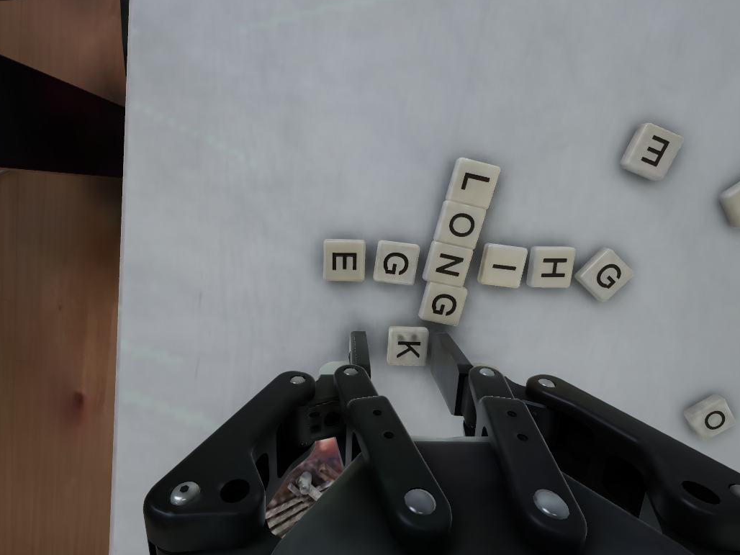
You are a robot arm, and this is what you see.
Point 719,110 and point 13,137: which one is nearer to the camera?
point 719,110
Point 536,313 and point 220,227: which one is nearer to the camera?
point 220,227
How far away from the viewer does point 435,59 sit, in inches?
5.6 inches
